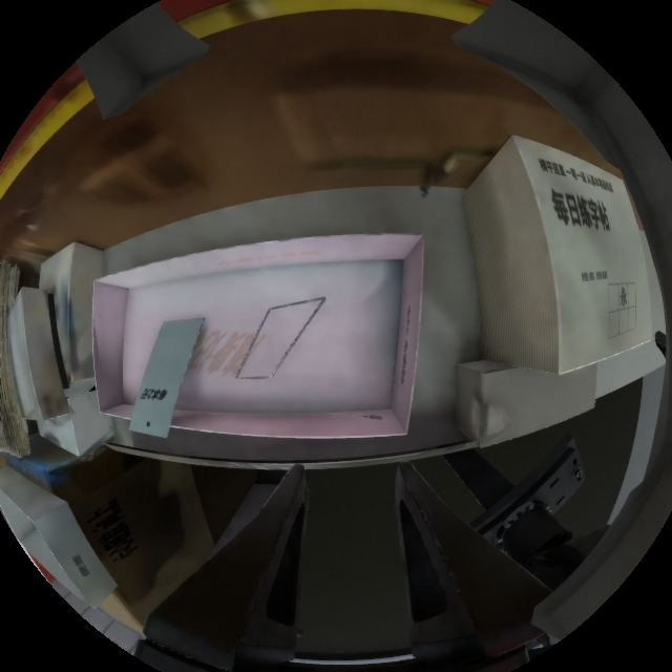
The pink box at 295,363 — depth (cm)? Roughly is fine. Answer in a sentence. It's about 26 centimetres away.
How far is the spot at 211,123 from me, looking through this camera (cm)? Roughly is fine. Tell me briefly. Approximately 13 centimetres.
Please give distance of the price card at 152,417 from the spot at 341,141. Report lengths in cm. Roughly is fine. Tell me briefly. Somewhere around 32 centimetres.
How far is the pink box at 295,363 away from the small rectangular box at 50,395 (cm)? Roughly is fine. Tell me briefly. Roughly 32 centimetres.
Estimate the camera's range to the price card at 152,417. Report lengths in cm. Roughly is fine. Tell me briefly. Approximately 21 centimetres.
